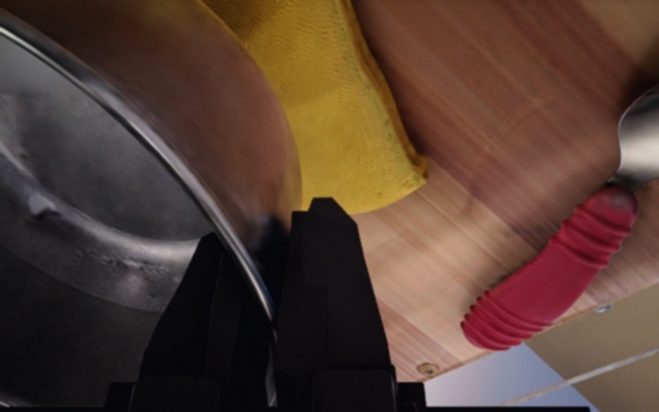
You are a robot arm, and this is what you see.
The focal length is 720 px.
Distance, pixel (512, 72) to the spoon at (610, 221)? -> 50 millimetres
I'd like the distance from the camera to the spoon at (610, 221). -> 196 millimetres
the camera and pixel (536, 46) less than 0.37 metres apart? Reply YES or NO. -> YES
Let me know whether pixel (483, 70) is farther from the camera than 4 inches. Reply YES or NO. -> YES
